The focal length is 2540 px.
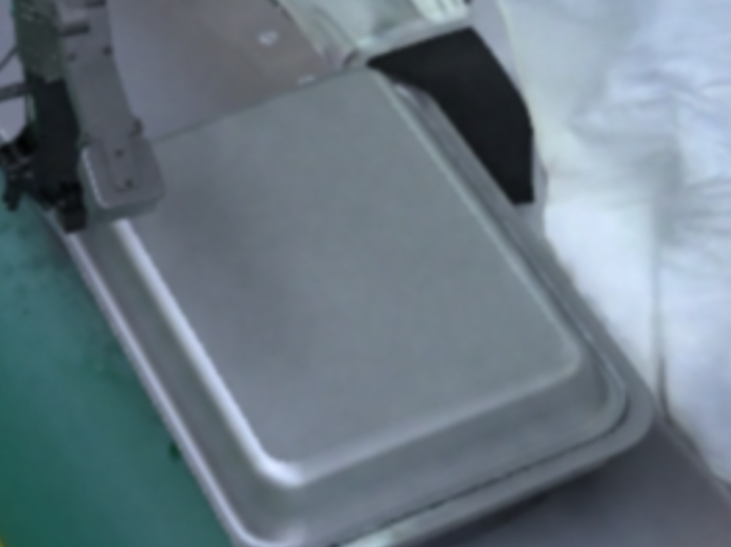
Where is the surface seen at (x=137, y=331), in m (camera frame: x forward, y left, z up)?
(1.622, 0.146, -0.037)

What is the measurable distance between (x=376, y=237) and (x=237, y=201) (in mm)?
97

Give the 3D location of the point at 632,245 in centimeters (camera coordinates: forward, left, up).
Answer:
(168.1, -17.7, 1.8)

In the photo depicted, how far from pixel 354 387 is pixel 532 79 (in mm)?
357

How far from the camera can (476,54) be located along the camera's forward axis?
1899 mm

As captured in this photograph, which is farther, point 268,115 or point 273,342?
point 268,115

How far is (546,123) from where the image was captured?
1.765 m

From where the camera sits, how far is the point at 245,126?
1684 mm

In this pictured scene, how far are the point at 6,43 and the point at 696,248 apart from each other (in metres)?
0.564

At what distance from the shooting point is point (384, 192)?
5.361 feet

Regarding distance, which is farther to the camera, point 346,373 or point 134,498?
point 134,498

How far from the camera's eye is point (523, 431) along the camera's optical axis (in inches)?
60.31

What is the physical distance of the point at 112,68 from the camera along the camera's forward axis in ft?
4.919

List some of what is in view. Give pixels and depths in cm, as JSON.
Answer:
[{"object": "steel tray", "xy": [340, 201], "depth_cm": 163.1}]

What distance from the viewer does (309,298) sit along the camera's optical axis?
1.574m

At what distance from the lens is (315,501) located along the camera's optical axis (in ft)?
4.891

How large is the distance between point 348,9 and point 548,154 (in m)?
0.240

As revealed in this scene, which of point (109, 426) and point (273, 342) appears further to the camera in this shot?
point (109, 426)
